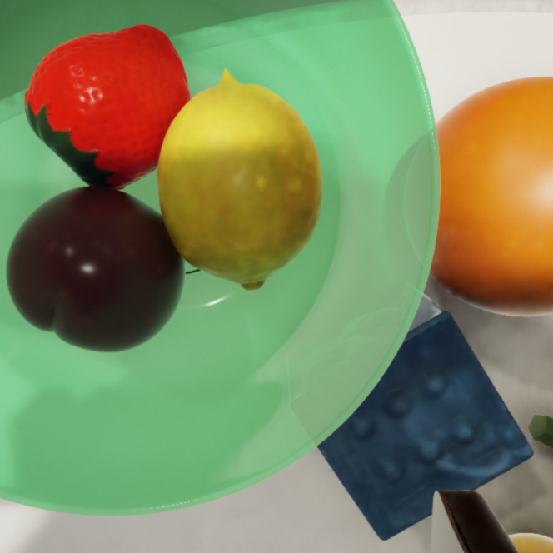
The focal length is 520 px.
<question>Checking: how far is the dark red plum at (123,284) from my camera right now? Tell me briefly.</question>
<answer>14.8 cm, roughly.</answer>
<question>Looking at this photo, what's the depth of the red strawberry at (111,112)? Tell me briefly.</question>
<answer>15.1 cm from the camera.</answer>
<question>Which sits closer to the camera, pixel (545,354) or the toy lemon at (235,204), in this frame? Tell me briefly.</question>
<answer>The toy lemon at (235,204), by the look of it.</answer>
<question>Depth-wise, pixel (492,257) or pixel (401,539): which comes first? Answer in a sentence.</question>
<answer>Pretty sure it's pixel (492,257).</answer>
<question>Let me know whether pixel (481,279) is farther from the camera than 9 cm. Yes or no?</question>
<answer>yes</answer>
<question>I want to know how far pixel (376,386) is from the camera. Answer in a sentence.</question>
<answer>It's about 15.4 cm away.</answer>
